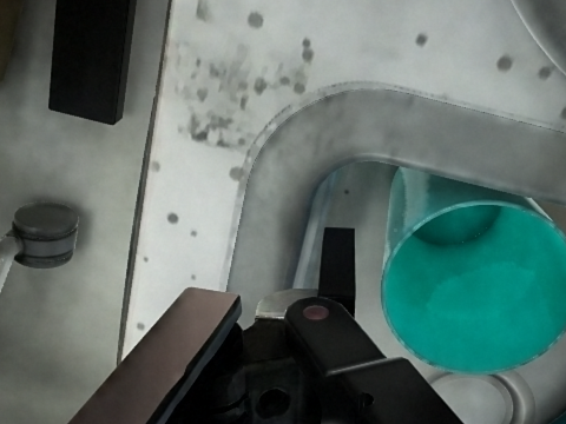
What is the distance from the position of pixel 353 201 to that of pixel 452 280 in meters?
0.042

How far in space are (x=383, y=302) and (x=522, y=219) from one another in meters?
0.061

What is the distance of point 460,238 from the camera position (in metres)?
0.227

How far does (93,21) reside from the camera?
66.9 cm

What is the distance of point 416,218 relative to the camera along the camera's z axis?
16.1 centimetres

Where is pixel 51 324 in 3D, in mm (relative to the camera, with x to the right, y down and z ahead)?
(-280, 138, 857)

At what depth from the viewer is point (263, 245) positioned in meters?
0.160

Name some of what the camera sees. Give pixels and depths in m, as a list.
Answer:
- turquoise cup [439, 298]: 0.200 m

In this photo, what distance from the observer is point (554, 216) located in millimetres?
223

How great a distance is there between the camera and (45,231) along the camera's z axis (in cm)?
73.6

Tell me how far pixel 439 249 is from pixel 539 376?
68 millimetres

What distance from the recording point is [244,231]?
16.0 centimetres

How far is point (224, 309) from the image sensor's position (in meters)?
0.112

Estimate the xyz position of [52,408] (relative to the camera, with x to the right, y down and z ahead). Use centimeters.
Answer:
(-29.6, 25.5, 90.8)
